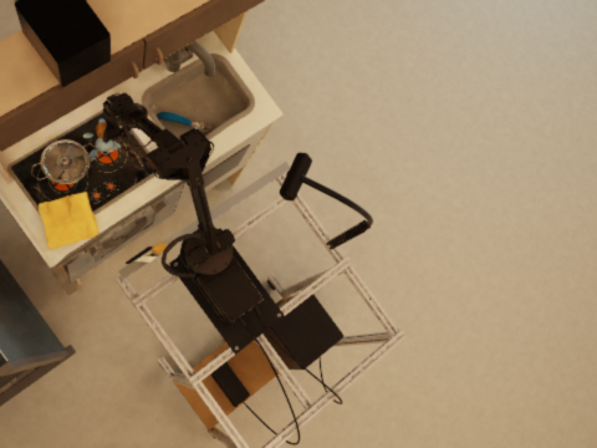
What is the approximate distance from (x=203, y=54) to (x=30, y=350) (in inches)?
30.87

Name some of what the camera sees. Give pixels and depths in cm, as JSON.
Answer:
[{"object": "silver metal pot lid", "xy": [71, 157], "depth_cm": 145.1}, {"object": "blue handled spoon", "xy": [200, 126], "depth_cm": 164.6}, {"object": "black box", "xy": [64, 29], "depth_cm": 100.1}, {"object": "yellow cloth", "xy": [69, 219], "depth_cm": 144.3}, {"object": "oven door", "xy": [137, 228], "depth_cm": 164.0}]

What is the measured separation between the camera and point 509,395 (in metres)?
2.391

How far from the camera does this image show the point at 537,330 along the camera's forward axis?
2.474 metres

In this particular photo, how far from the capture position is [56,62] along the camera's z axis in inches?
39.14

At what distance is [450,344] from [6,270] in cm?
151.4

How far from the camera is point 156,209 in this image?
157.9 centimetres

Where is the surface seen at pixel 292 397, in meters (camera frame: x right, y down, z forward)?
(-0.019, 0.578, 2.187)

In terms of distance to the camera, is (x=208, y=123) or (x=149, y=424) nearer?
(x=208, y=123)

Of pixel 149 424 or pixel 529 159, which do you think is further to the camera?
pixel 529 159

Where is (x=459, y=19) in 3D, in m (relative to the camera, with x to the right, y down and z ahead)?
(0.653, -0.830, 2.665)

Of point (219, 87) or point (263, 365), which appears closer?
point (219, 87)

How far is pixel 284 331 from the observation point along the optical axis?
6.127 feet

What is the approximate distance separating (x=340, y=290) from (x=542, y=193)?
3.092 feet

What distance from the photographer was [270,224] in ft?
7.501

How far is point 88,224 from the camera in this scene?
4.780ft

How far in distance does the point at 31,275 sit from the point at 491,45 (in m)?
1.955

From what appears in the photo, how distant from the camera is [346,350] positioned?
226.6 cm
